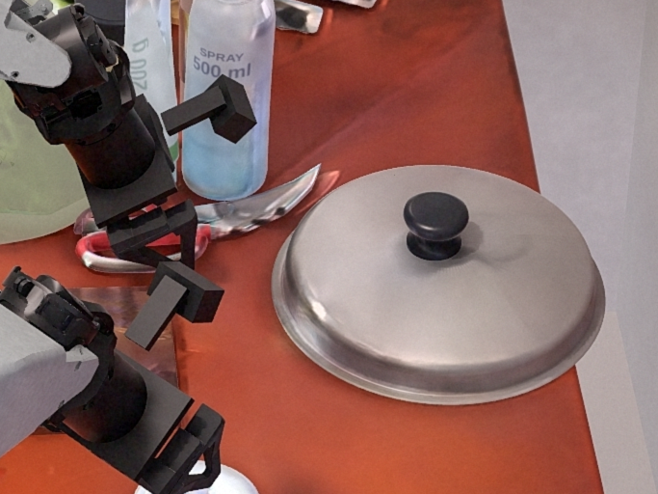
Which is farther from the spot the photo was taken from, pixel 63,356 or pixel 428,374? pixel 428,374
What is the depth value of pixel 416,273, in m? 2.88
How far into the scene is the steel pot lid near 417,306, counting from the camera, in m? 2.86
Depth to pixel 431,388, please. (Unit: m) 2.84
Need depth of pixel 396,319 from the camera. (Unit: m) 2.86
